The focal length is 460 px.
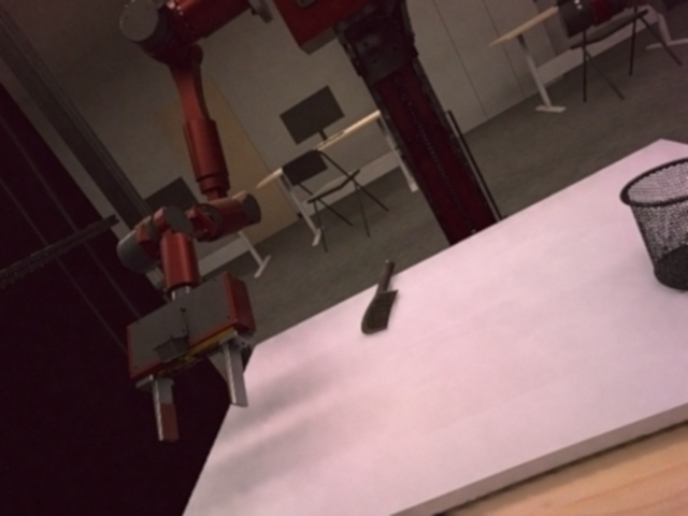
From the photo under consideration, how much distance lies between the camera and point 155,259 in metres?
0.684

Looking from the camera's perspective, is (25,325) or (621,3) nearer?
(621,3)

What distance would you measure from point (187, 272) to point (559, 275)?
47.5 cm

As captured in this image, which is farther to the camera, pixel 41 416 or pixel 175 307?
pixel 41 416

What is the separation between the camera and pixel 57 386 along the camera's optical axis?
1315 millimetres

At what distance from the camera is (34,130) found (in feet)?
5.705

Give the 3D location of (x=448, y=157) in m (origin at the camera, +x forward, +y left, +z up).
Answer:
(1.211, -0.276, 0.264)

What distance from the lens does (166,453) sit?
156.1cm

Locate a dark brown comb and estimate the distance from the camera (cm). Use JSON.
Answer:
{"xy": [377, 313], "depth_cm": 73.7}

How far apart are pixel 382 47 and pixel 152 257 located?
72.8 centimetres

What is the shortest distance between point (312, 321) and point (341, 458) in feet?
1.292

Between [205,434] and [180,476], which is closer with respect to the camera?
[180,476]

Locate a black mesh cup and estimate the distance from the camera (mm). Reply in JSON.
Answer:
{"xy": [679, 282], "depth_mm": 445}

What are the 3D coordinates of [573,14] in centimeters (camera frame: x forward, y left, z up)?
(89.9, -44.8, 47.5)

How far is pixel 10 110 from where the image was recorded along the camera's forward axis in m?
1.681

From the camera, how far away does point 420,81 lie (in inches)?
44.37

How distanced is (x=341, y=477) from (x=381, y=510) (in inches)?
2.79

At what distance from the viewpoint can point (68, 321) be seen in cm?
148.5

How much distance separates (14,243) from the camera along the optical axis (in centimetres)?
144.6
